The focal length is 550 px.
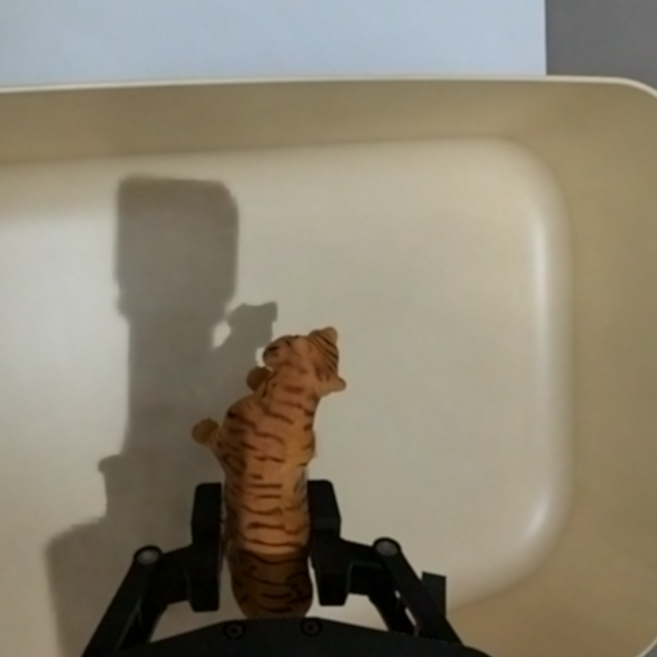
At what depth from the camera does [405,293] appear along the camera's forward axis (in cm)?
27.6

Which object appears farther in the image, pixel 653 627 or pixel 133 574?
pixel 653 627

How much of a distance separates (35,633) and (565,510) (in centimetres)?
27.5

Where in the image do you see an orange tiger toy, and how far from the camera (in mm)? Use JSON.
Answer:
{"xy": [260, 488], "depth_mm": 141}

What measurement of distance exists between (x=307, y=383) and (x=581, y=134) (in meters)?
0.187

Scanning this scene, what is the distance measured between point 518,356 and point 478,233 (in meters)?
0.071

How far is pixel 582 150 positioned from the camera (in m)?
0.264

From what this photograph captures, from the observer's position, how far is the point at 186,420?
23.7 centimetres

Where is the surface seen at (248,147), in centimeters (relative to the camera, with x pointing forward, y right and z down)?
(22.1, -3.3, -7.2)

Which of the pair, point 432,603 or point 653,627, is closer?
point 432,603

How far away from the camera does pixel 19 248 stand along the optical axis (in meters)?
0.203

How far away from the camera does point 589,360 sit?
0.296 metres

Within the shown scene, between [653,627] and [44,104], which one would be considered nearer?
[44,104]

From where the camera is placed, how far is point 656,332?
0.265 metres

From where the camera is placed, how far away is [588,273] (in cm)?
28.9

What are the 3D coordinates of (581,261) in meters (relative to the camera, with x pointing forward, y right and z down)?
(0.291, 0.124, -0.032)

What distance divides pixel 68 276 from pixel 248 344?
0.081 metres

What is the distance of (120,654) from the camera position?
103 millimetres
